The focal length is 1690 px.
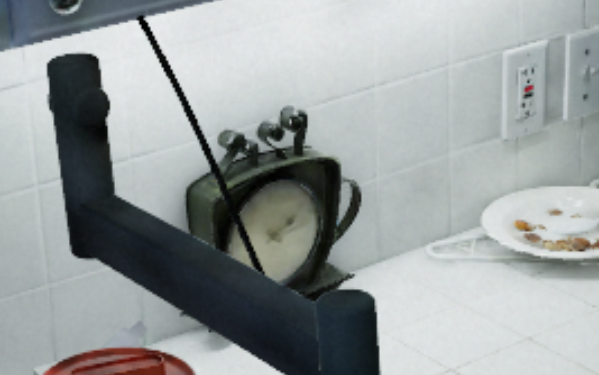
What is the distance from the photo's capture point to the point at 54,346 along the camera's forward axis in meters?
1.791

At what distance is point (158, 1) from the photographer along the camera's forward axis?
1.368m

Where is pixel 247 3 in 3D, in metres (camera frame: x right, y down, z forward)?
(-0.055, -0.197, 1.811)

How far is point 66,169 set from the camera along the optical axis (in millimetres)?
889

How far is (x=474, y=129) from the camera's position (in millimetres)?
2073

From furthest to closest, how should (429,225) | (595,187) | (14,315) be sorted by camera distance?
(595,187)
(429,225)
(14,315)

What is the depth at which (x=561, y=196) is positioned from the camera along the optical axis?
2.142 meters

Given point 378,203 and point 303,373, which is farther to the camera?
point 378,203

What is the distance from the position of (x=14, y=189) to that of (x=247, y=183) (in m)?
0.264

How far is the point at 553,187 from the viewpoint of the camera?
2157 mm

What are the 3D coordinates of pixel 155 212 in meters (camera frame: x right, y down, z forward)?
(-0.155, 0.027, 1.818)

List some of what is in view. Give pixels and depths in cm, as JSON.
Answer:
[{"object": "white plate", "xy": [501, 221], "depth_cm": 208.1}]

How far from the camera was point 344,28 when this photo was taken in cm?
190.2

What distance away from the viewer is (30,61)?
1.670 meters

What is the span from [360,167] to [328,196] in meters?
0.088

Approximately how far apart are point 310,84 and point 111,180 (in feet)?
3.319

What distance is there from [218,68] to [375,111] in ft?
0.779

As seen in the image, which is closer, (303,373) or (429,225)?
(303,373)
